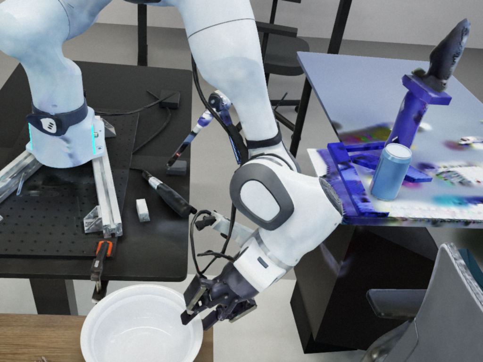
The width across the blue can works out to 73 mm.
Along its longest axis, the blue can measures 146 mm.
